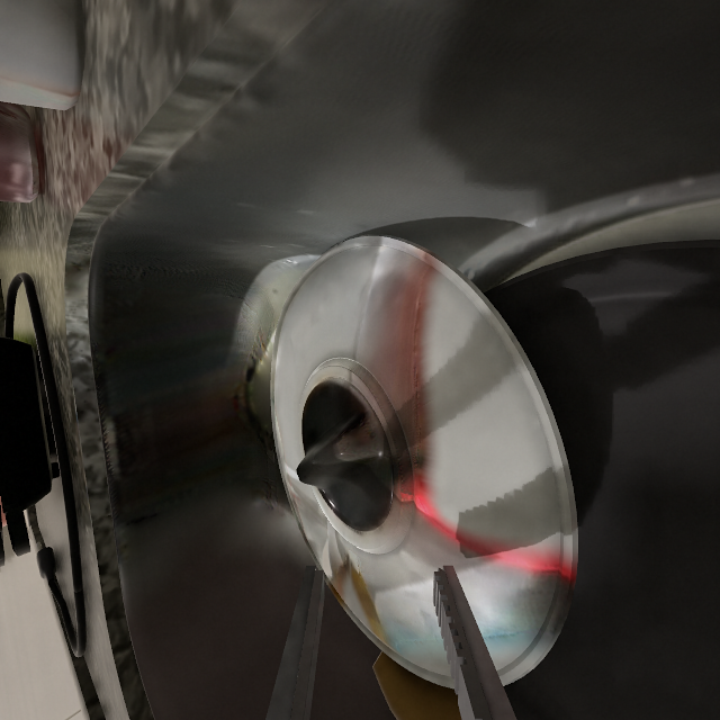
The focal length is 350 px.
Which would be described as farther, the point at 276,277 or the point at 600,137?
the point at 276,277

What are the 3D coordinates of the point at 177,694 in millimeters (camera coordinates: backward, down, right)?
(-228, 221, -121)

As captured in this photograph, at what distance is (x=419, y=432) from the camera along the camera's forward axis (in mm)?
144

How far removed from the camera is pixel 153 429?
0.821ft

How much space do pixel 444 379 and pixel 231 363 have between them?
0.21 m

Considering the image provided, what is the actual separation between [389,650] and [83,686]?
0.32 metres

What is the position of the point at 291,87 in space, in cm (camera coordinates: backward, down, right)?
(-7.9, -6.2, -1.6)

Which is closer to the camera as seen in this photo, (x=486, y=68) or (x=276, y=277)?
(x=486, y=68)

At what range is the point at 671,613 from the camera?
12.6 centimetres

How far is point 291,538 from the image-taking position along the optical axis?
293 mm

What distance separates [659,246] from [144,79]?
0.15 meters

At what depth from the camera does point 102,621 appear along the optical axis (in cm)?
24.0

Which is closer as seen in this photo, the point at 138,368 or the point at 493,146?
the point at 493,146

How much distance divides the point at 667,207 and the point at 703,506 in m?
0.10

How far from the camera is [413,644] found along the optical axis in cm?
16.7

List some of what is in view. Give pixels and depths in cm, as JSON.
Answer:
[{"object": "black power cord", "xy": [50, 565], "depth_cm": 41.3}, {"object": "pot lid", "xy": [387, 374], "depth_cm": 15.5}]

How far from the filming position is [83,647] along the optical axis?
0.996 feet

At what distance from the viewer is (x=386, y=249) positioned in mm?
159
